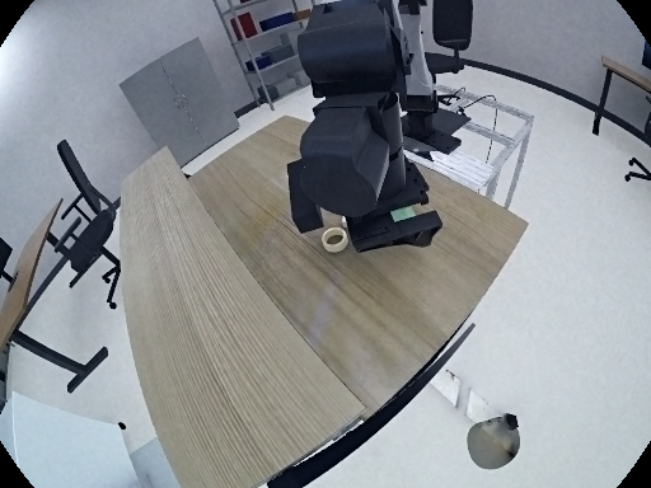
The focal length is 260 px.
How far is the wooden ring at (336, 247) from where the picture was taken in centimeters? Answer in a sentence.
Answer: The camera is separated from the wooden ring at (336, 247) by 41.1 cm.
What depth would a depth sensor at the camera report for pixel (192, 181) in centimeters? Answer in a sentence.
Answer: Pixel (192, 181) lies at roughly 71.4 cm from the camera.
Hey, which is nearer the camera, pixel (310, 428) or pixel (127, 209)? Answer in a sentence.
Answer: Out of pixel (310, 428) and pixel (127, 209), closest to the camera is pixel (310, 428).
